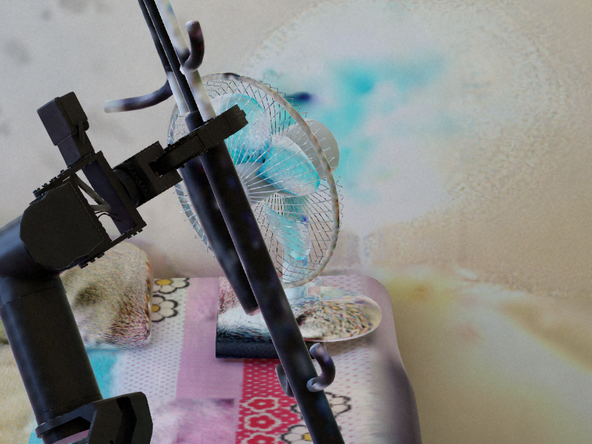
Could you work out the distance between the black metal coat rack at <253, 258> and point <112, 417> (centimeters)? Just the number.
33
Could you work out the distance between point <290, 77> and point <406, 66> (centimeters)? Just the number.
19
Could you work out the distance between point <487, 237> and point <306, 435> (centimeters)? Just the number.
64
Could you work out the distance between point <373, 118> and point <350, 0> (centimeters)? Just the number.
20
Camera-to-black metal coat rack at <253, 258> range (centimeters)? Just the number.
283
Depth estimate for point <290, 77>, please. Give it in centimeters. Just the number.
395
